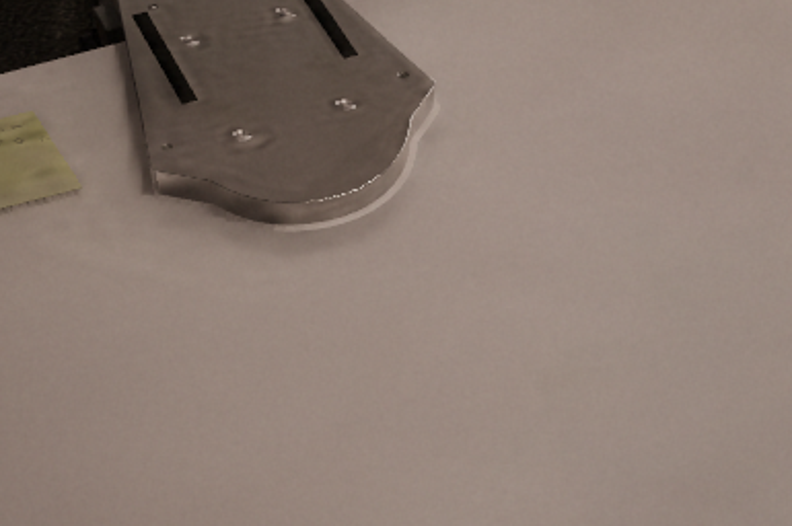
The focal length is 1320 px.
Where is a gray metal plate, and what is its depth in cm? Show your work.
Position in the image: (227, 124)
Opposite edges: (140, 115), (376, 30)
Apparent size = sqrt((376 - 140)**2 + (115 - 30)**2) = 251 px
Real size ~ 16.8 cm
Depth = focal length * real size / apparent size = 1320 * 16.8 / 251 = 88.4 cm
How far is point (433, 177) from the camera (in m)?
0.829
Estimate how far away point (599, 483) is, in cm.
69.0
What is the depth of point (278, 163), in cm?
80.1
